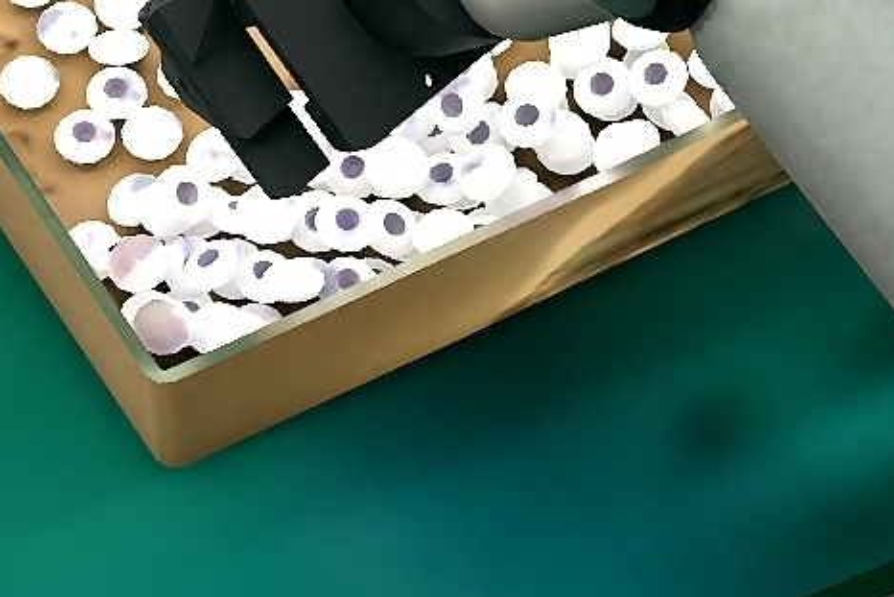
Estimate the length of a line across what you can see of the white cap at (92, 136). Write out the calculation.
Real size ≈ 1.9 cm
Edge pixels: (54, 136), (115, 136)
Size in pixels = 115 - 54 = 61 px
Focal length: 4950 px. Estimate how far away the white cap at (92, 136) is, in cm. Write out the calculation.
Depth = focal length · real size / size in pixels = 4950 · 1.9 / 61 = 154.2 cm
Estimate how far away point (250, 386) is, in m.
1.499
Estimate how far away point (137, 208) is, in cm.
153.4
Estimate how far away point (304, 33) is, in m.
1.361
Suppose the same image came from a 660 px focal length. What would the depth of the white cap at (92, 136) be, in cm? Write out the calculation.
Depth = focal length · real size / size in pixels = 660 · 1.9 / 61 = 20.6 cm
